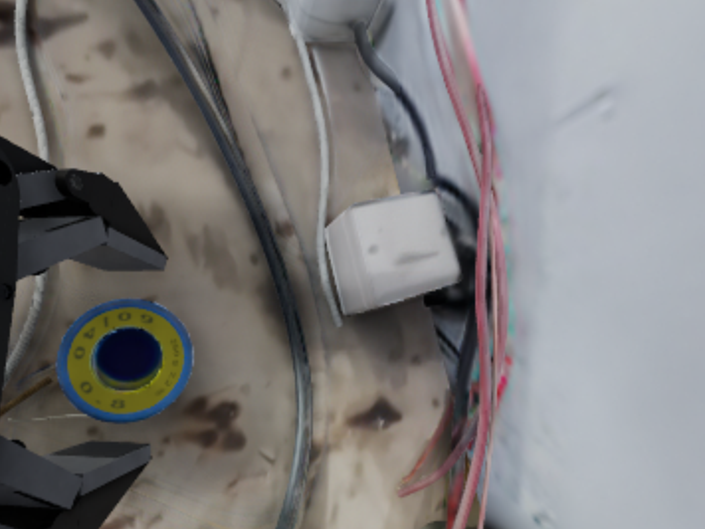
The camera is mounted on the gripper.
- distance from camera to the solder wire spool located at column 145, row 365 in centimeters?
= 13.9
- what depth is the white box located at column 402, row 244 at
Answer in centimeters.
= 20.6
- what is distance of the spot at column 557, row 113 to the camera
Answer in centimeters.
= 16.7
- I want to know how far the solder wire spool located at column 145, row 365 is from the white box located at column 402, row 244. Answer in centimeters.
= 13.7
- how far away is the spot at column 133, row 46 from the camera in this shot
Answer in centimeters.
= 20.6
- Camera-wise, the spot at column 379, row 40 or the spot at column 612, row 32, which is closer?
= spot at column 612, row 32
